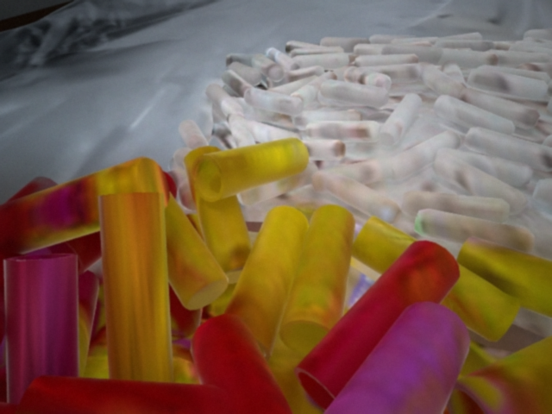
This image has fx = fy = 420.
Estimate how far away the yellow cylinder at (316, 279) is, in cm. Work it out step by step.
Physical size ~ 1.4 cm
Edge pixels: (295, 273), (347, 288)
Apparent size = sqrt((347 - 295)**2 + (288 - 273)**2) = 54 px
Distance = focal length * physical size / apparent size = 420 * 1.4 / 54 = 10.9 cm
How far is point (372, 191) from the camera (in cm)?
14.5
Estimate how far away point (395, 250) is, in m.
0.12
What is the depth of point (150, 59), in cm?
26.3
